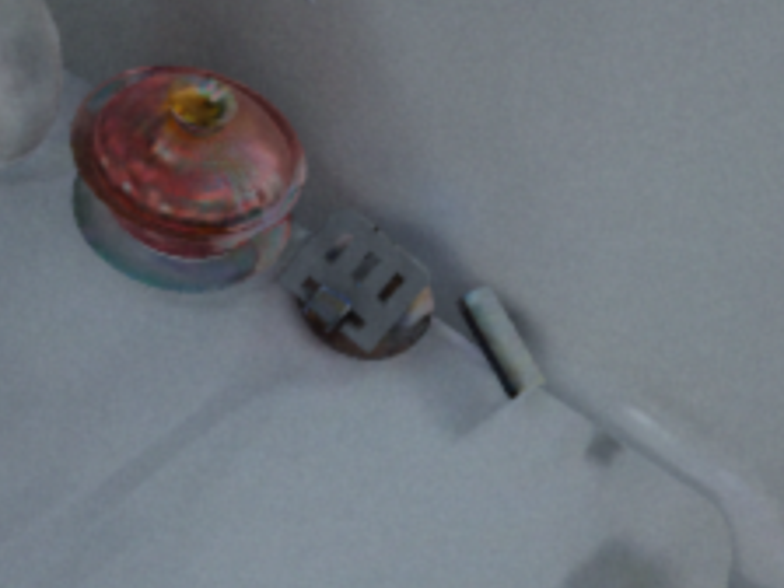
For the red lidded container, the width is 0.097 m.
From the viewpoint of this photo, the red lidded container is 0.331 m away.
The z-distance from the camera to the red bowl near (159,239) is 0.358 m.
The distance from the camera to the small cylinder comes out to 0.473 m.
